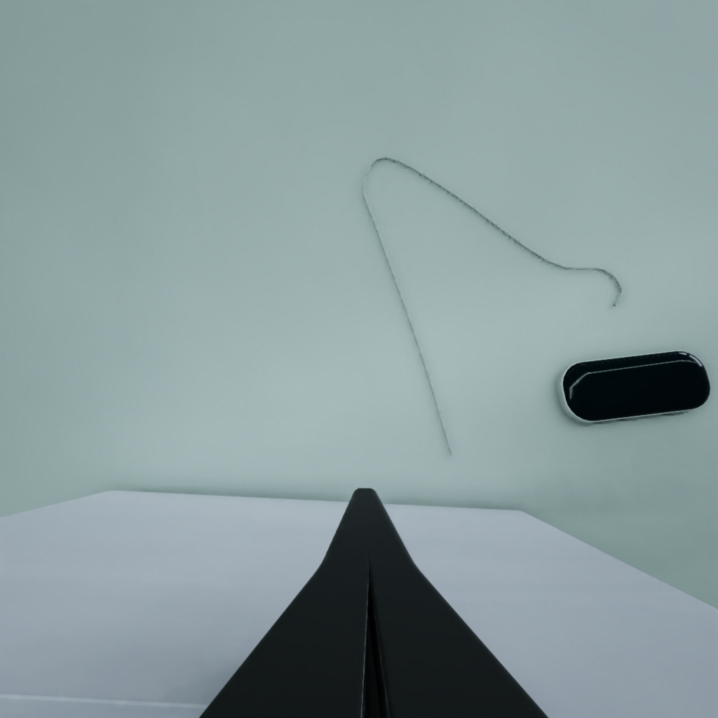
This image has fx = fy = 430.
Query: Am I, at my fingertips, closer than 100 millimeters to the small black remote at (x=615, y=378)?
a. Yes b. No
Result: b
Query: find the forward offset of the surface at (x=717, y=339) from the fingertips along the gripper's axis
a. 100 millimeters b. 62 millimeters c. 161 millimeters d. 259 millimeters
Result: d
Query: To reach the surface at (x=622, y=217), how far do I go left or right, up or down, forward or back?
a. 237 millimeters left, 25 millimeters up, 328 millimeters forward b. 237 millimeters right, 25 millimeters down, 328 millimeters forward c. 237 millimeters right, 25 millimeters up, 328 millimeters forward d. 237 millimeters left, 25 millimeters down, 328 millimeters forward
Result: c
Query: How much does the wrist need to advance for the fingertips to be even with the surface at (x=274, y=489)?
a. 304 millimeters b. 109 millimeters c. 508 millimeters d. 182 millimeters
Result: d
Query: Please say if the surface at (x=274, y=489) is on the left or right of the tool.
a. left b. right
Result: a
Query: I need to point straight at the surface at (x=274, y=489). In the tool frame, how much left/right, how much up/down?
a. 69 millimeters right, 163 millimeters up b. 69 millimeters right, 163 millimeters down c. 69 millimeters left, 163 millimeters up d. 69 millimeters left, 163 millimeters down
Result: d
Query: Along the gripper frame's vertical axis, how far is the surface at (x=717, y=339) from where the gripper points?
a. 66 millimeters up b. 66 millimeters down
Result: b
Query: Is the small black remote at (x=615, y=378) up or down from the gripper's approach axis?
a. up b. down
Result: b
